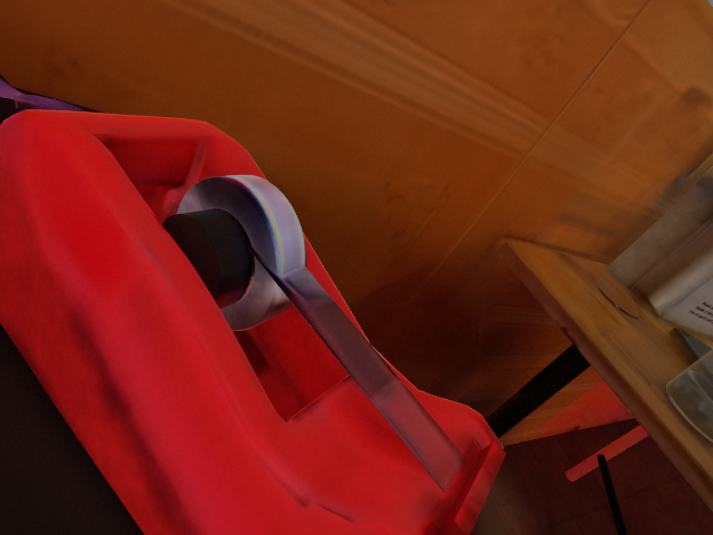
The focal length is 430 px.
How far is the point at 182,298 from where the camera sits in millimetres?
93

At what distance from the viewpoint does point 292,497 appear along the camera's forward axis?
86mm

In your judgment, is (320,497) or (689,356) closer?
(320,497)

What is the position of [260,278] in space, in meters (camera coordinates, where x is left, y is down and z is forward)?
(0.025, 0.003, 0.112)

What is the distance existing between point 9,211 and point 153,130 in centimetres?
4.3

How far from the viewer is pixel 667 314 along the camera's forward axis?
1.889 ft

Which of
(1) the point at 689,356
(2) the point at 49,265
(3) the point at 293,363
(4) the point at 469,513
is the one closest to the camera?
(4) the point at 469,513

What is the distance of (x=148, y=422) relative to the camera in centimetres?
10.0

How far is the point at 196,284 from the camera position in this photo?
0.320 feet

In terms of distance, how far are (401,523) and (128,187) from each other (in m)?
0.09

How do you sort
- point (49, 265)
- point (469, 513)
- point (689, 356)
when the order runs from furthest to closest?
point (689, 356)
point (49, 265)
point (469, 513)

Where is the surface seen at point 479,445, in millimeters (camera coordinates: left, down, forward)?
(-30, 44, 107)

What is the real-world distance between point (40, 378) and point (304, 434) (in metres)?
0.09

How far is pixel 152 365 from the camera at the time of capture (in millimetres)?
97

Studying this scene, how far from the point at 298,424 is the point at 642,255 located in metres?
0.66

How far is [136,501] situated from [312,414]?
0.05m

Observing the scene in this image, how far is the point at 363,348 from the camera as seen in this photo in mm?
106

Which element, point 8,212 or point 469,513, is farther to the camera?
point 8,212

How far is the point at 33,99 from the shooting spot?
0.17 meters

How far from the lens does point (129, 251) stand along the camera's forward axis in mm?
95

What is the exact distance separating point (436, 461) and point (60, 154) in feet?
0.36

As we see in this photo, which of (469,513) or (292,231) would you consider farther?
(292,231)

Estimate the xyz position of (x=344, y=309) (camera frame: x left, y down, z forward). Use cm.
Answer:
(0.3, 1.2, 12.7)
